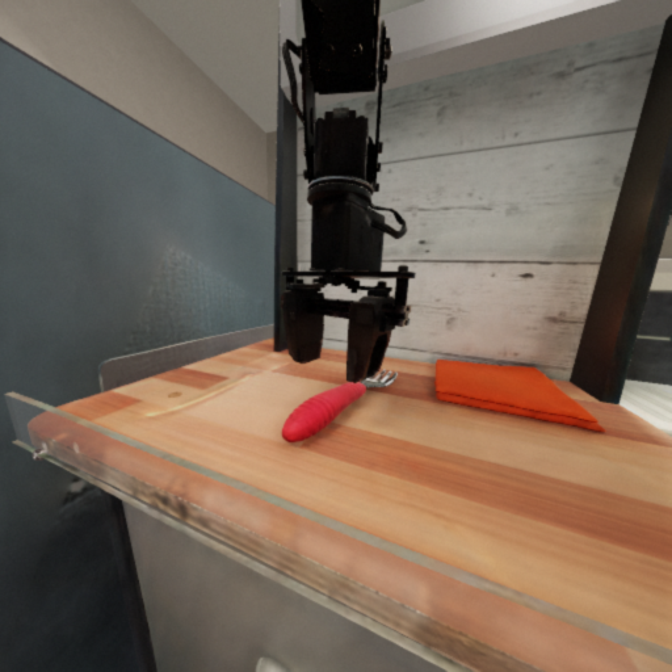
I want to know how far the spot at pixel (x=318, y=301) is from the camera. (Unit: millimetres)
155 millimeters
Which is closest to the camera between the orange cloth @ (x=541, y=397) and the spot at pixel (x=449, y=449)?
The spot at pixel (x=449, y=449)
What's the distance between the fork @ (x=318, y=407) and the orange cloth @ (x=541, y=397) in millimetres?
182 millimeters
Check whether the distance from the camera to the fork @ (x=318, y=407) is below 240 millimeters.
Yes
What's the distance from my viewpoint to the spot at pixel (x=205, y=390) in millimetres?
192 millimeters
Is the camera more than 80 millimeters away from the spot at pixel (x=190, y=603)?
Yes
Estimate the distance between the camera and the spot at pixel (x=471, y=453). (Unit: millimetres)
129 millimeters
